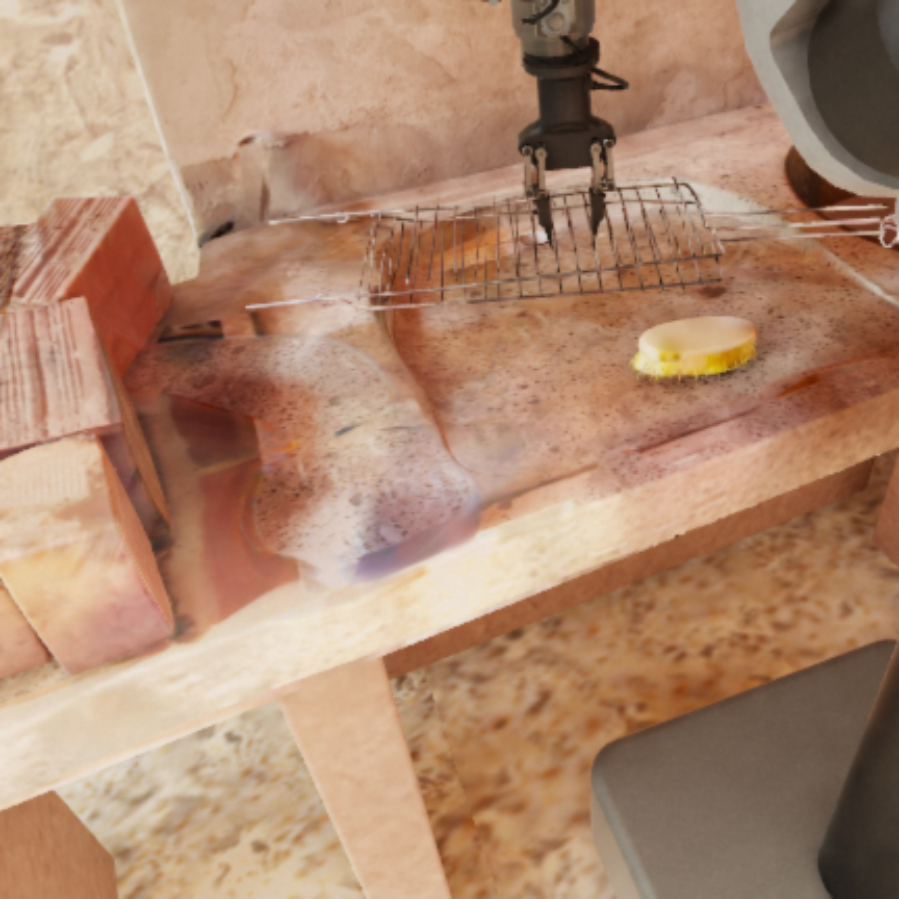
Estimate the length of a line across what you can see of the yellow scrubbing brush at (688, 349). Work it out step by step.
True size ~ 11.2 cm
Opposite edges: (634, 356), (755, 341)
Size in the image = sqrt((755 - 634)**2 + (356 - 341)**2) = 122 px
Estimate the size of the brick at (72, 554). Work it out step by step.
True size ~ 15.5 cm
Opposite edges: (24, 451), (120, 657)
Size in the image = sqrt((120 - 24)**2 + (657 - 451)**2) = 227 px
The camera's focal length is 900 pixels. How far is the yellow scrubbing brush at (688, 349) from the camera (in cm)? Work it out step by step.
Depth = focal length * true size / size in the image = 900 * 11.2 / 122 = 82.6 cm
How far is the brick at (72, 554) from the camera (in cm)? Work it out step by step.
Depth = focal length * true size / size in the image = 900 * 15.5 / 227 = 61.5 cm
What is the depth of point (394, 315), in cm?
98.2
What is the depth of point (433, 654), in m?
1.703
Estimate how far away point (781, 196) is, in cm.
106.9
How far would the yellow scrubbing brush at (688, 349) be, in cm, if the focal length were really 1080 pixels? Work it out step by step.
Depth = focal length * true size / size in the image = 1080 * 11.2 / 122 = 99.1 cm
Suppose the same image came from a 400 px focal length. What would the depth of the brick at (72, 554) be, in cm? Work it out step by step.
Depth = focal length * true size / size in the image = 400 * 15.5 / 227 = 27.3 cm
